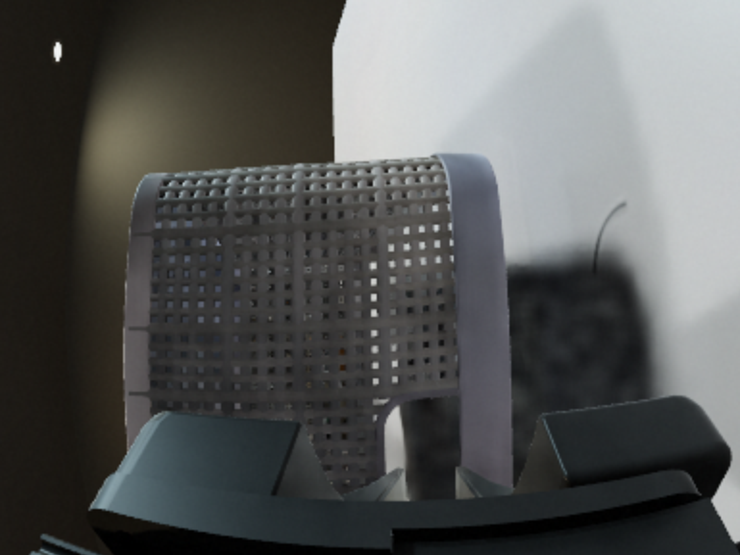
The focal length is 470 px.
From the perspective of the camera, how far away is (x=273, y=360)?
0.143 metres

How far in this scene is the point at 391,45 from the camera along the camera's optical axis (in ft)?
1.460

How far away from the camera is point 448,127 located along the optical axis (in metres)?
0.313

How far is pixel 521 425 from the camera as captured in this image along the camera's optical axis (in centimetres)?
23.8

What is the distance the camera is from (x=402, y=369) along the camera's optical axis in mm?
146

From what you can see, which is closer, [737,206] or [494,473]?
[737,206]

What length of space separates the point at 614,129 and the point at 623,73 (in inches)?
0.87

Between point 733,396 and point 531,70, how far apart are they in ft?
0.571

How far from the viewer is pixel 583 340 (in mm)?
185

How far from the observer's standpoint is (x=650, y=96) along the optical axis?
13.4 centimetres

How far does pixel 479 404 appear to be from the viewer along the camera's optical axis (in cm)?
14.5

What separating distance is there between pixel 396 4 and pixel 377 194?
1.199 feet

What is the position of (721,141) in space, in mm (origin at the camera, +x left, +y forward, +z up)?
(-104, 107, 38)

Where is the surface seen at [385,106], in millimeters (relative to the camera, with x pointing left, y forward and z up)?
(-14, 474, 180)

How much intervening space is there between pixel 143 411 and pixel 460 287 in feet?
0.363

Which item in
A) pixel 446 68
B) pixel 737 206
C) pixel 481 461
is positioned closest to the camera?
pixel 737 206

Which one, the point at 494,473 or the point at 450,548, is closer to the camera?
the point at 450,548
